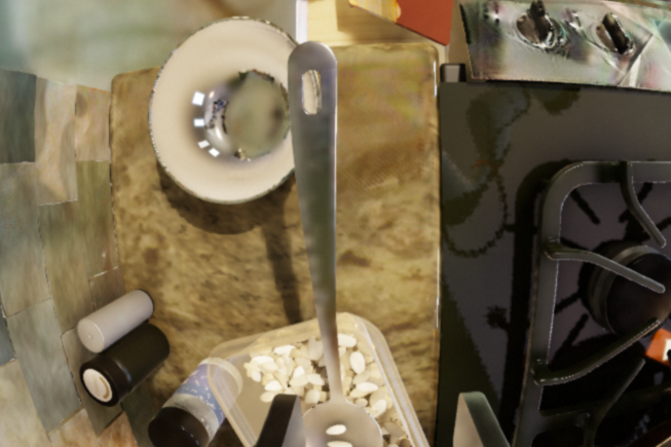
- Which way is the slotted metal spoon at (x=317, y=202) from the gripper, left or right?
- left
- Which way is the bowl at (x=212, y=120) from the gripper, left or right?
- left
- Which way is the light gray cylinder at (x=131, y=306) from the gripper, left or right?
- left
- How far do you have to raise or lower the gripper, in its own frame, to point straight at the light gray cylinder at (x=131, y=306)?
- down by 2.3 inches
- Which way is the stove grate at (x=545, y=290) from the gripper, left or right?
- right
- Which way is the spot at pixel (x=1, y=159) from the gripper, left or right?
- left
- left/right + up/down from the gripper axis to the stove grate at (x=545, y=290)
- right by 4.9 inches and down by 1.2 inches
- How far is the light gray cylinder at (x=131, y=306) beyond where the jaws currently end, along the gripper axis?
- around 7.1 inches
